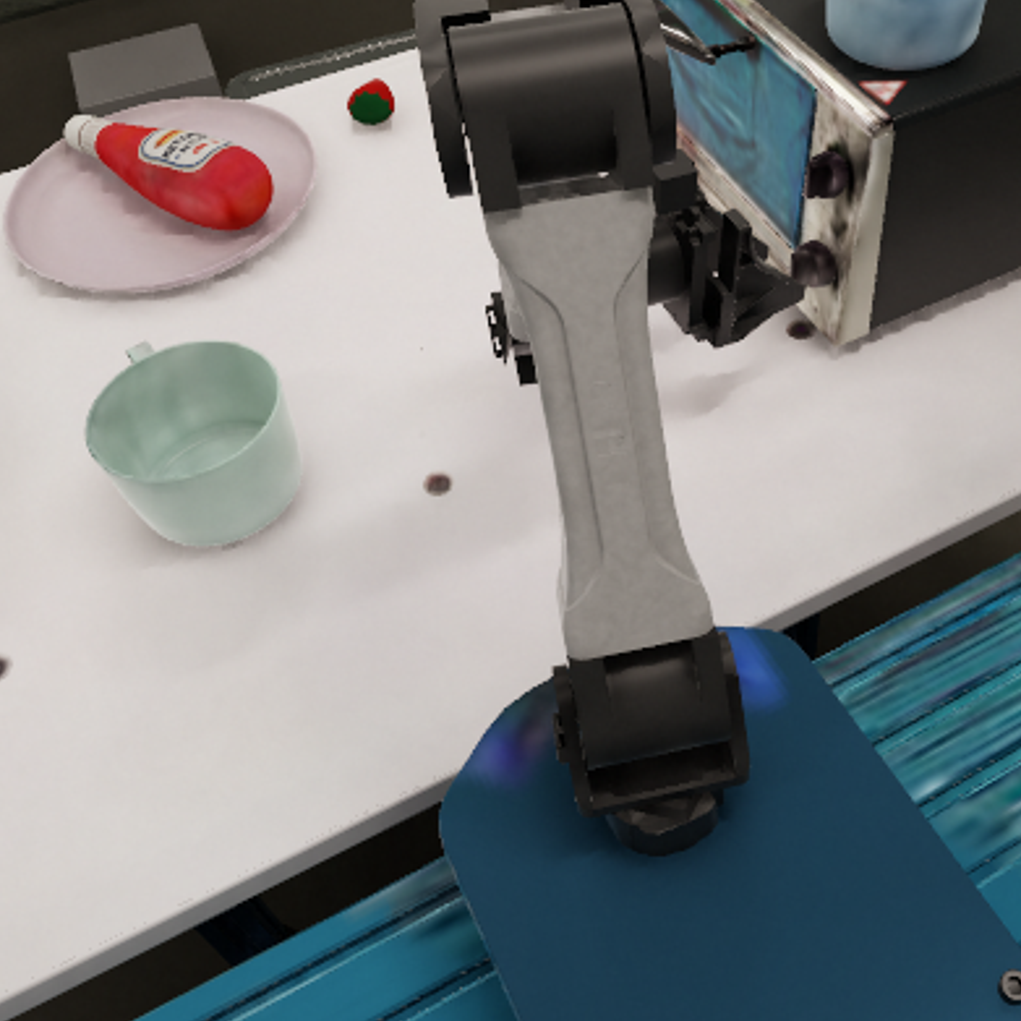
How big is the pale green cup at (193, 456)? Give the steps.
Physical size ≈ 14.3 cm
Opposite edges: (193, 339), (193, 545)
Size in the image = 545 − 339 = 206 px
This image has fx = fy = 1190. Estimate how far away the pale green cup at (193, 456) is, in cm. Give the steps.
Depth = focal length × physical size ÷ size in the image = 1190 × 14.3 ÷ 206 = 82.6 cm
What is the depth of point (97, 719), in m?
0.73
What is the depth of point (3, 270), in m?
1.02
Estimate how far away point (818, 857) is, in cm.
56.9
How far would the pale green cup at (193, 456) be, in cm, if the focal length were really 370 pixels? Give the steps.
Depth = focal length × physical size ÷ size in the image = 370 × 14.3 ÷ 206 = 25.7 cm
